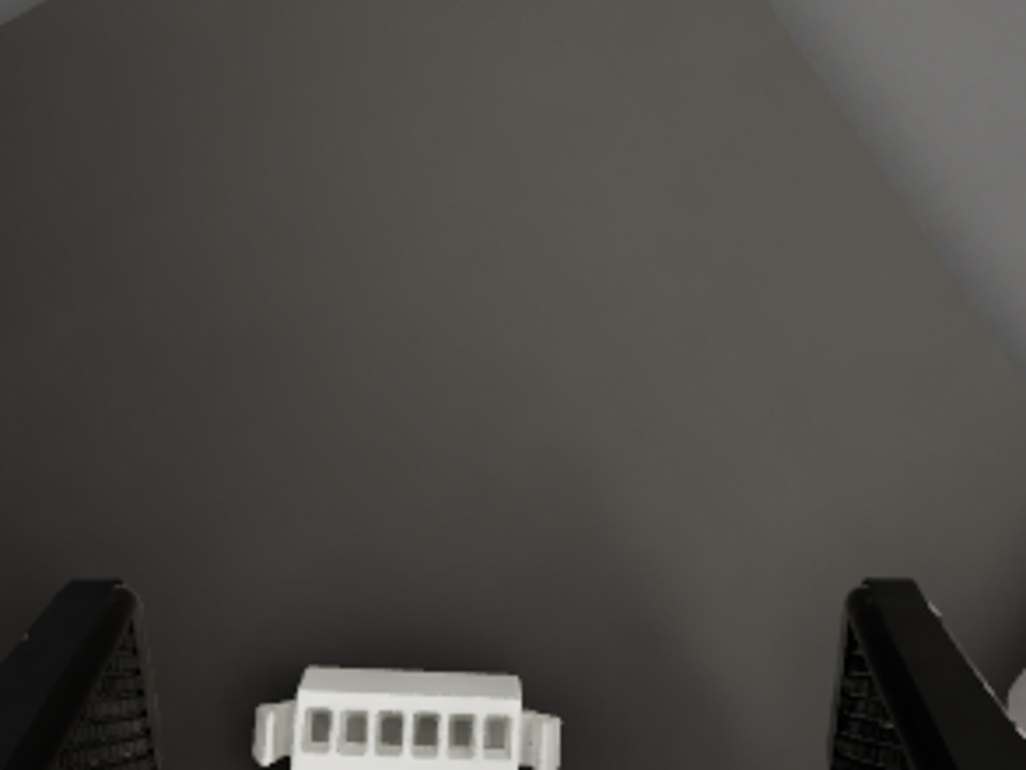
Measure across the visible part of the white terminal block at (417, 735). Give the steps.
Physical size ≈ 3.1 cm
Edge pixels: (256, 729), (559, 741)
Size in pixels = √((559 - 256)² + (741 - 729)²) = 303 px
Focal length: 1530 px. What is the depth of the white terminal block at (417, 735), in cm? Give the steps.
Depth = focal length × physical size / size in pixels = 1530 × 3.1 / 303 = 15.7 cm
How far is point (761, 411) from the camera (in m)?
0.178
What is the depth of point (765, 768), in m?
0.169
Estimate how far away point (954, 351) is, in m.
0.181
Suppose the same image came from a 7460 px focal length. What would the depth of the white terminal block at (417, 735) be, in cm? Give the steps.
Depth = focal length × physical size / size in pixels = 7460 × 3.1 / 303 = 76.3 cm
